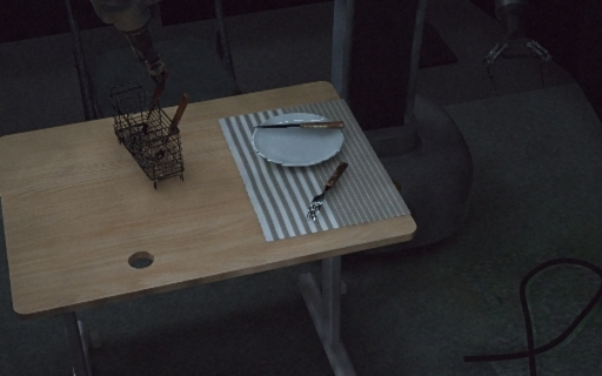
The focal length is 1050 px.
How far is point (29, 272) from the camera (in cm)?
202.0
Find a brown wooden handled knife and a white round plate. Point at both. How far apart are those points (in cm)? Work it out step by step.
Brown wooden handled knife: pixel (336, 123), depth ≈ 234.4 cm
White round plate: pixel (281, 150), depth ≈ 230.8 cm
Offset in the image plane ≈ 13.7 cm
Depth offset = 234.4 − 230.8 = 3.6 cm
Total distance = √(offset in the image plane² + depth offset²) = √(13.7² + 3.6²) = 14.2 cm
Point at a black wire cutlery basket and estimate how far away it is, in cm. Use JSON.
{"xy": [132, 150], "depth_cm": 228.0}
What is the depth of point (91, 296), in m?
1.963
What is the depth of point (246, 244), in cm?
207.2
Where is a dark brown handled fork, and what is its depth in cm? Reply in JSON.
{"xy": [340, 167], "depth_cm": 224.4}
